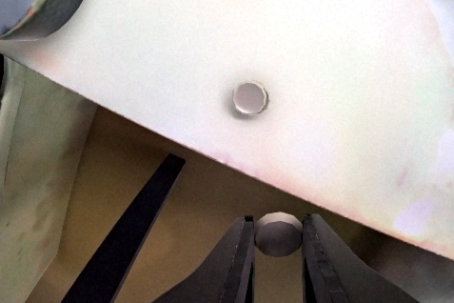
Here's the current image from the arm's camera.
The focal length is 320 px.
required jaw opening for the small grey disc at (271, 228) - 1.5cm
